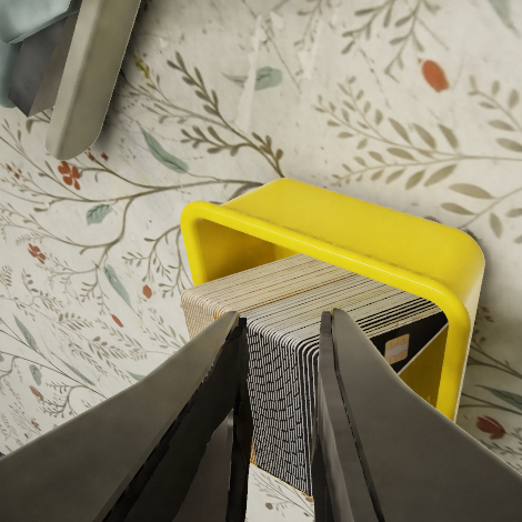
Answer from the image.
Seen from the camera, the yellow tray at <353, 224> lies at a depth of one hundred eighty-two millimetres.
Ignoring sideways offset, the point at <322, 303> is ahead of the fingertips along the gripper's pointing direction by seventy-eight millimetres.
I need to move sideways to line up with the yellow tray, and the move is sixteen millimetres to the right.
